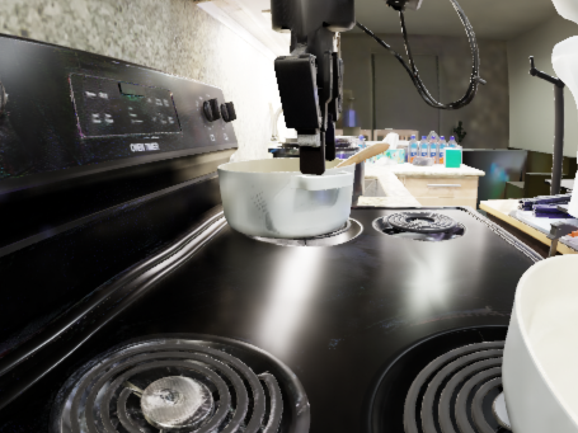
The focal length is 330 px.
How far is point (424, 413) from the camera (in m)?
0.160
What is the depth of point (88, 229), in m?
0.337
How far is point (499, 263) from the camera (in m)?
0.380
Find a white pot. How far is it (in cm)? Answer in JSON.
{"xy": [287, 197], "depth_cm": 48.2}
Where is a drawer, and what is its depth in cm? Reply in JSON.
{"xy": [426, 189], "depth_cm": 179.0}
